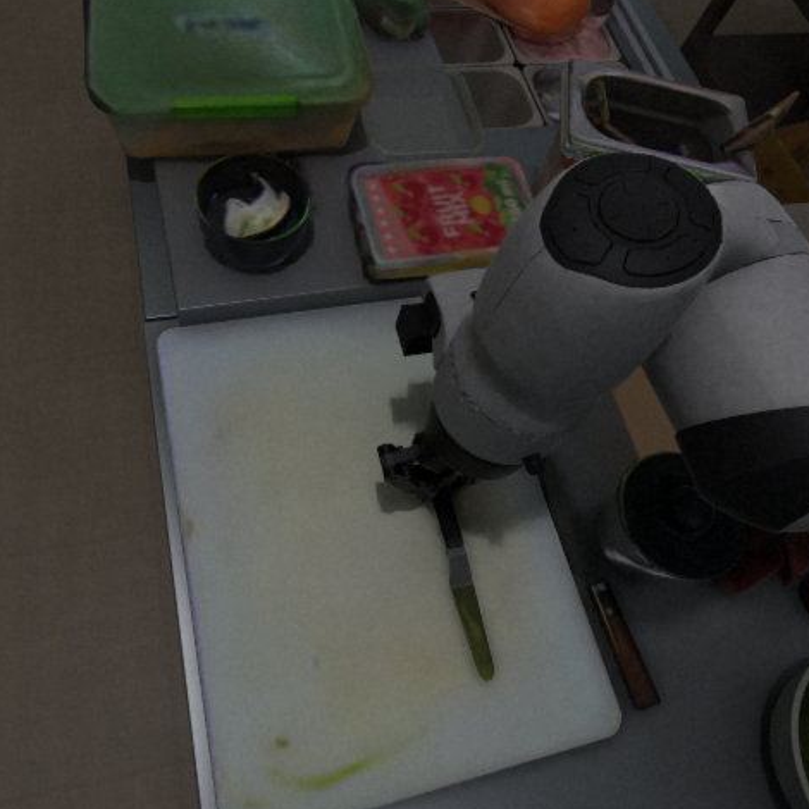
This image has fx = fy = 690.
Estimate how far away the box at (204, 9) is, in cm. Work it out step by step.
Real size ≈ 25.9 cm
Edge pixels: (82, 13), (354, 5)
Size in the image = √((354 − 82)² + (13 − 5)²) = 272 px
Depth = focal length × real size / size in the image = 690 × 25.9 / 272 = 65.7 cm
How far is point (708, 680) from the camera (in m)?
0.565
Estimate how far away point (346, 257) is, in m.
0.653
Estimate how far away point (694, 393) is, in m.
0.326
